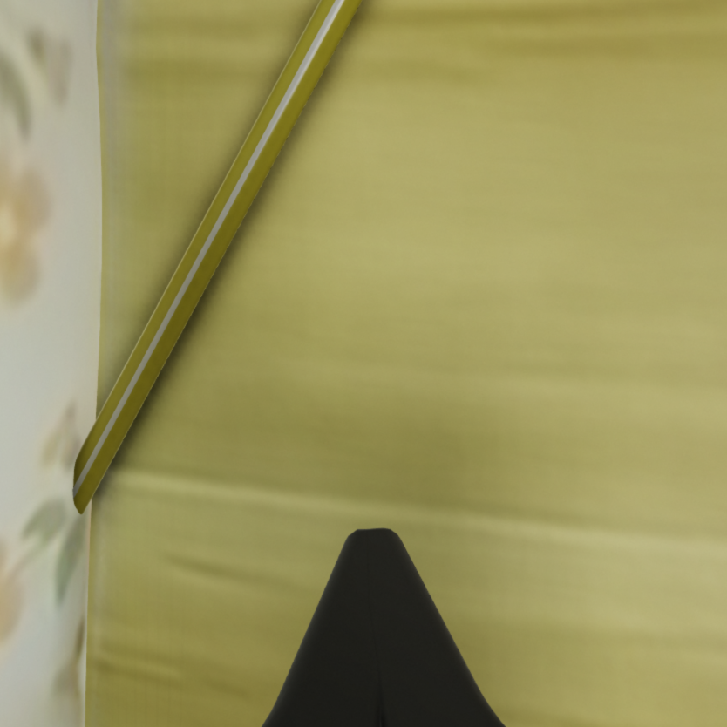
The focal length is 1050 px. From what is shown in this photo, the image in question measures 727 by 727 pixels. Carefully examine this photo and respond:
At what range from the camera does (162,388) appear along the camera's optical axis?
236 mm

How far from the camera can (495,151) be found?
8.12 inches

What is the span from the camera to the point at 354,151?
21.6cm

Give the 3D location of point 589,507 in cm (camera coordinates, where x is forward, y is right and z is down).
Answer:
(20.4, 4.4, 2.8)

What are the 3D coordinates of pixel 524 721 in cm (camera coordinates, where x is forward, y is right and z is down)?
(21.1, 3.2, 7.2)

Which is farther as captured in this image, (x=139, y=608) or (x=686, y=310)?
(x=139, y=608)

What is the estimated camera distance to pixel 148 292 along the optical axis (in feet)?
0.773

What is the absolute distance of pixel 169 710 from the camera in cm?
24.0

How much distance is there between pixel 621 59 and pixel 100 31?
11.6 cm

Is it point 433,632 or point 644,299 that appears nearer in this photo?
point 433,632

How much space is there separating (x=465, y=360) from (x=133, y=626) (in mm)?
100

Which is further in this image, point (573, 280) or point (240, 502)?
point (240, 502)

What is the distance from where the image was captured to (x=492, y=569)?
0.695 ft

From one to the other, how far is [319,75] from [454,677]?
0.160 metres

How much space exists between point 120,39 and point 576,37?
0.333 feet

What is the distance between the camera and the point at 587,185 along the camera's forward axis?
0.658ft

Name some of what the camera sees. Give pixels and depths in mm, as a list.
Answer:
- yellow pencil (152,363): 229 mm

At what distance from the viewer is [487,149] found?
0.678 feet
